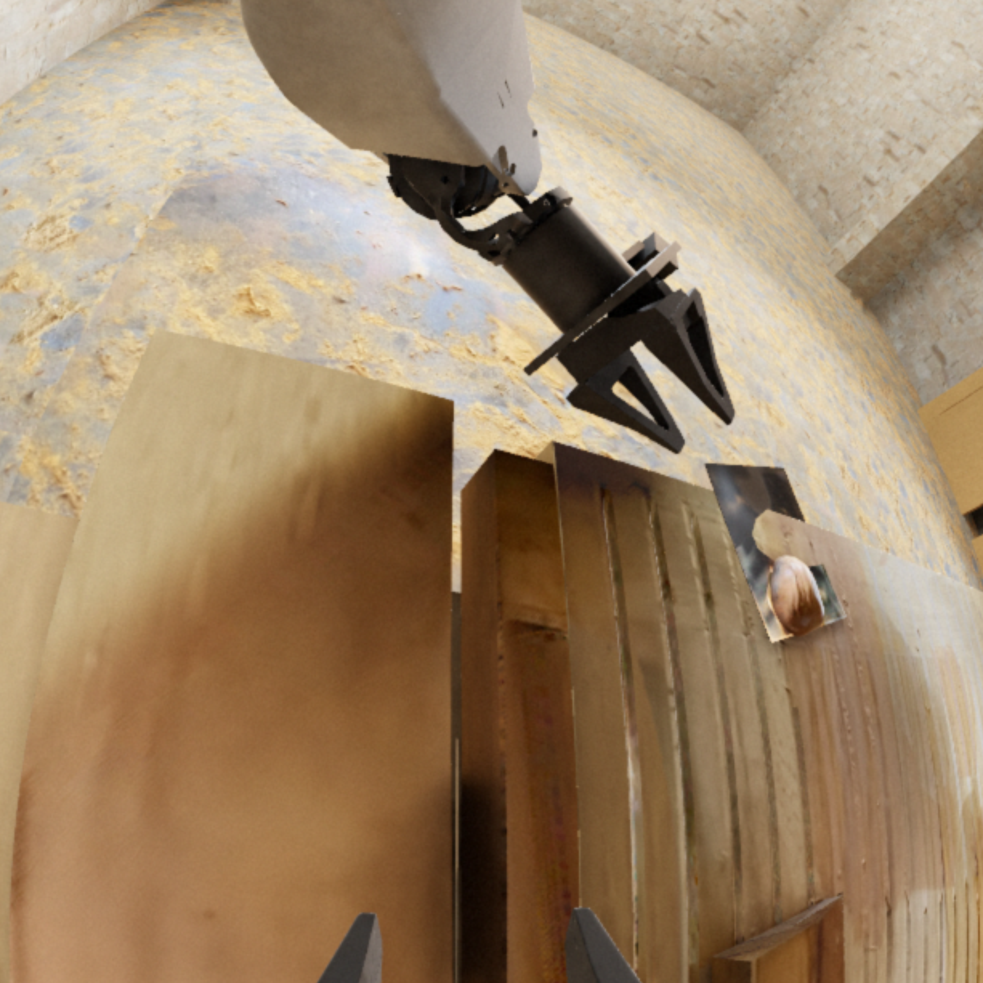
displacement to the surface at x=800, y=895, fingertip origin, gripper axes
Use cm. Reply in plain English.
Move the gripper 17.0 cm right, 14.8 cm down and 8.1 cm forward.

What distance lies between the surface at x=743, y=624 and the tips of the gripper? Use cm. Reply in plain English.
Something like 24.1 cm.

